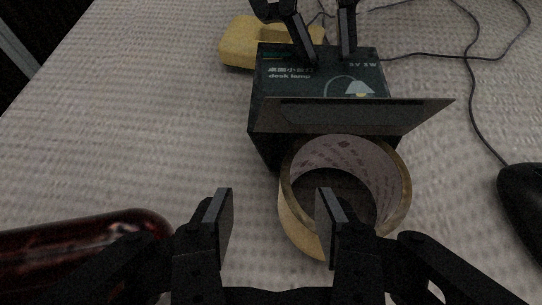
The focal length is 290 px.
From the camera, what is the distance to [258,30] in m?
0.337

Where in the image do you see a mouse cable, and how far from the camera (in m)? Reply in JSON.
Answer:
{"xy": [476, 128], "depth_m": 0.291}

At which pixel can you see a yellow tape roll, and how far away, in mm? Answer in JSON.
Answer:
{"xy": [384, 177], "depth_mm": 225}

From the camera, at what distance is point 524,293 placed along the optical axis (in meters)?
0.212

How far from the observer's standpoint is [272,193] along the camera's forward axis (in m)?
0.257

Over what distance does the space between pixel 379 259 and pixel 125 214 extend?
0.157 metres

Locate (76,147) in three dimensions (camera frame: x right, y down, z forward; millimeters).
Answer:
(-190, -4, 284)

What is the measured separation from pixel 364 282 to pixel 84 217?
0.182 m

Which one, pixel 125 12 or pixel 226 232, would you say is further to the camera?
pixel 125 12

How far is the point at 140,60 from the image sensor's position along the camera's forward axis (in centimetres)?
35.7

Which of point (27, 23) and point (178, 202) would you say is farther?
point (27, 23)

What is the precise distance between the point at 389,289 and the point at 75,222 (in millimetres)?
180

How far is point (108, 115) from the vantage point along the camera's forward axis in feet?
1.009

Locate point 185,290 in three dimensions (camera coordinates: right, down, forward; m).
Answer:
(-0.020, 0.033, 0.069)

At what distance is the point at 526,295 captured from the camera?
21.1 centimetres

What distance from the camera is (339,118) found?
149 mm

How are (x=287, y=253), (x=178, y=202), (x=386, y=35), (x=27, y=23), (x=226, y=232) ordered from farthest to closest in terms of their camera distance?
(x=27, y=23), (x=386, y=35), (x=178, y=202), (x=287, y=253), (x=226, y=232)

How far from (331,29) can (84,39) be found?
1.074 feet

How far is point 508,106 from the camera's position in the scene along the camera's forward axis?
1.029ft
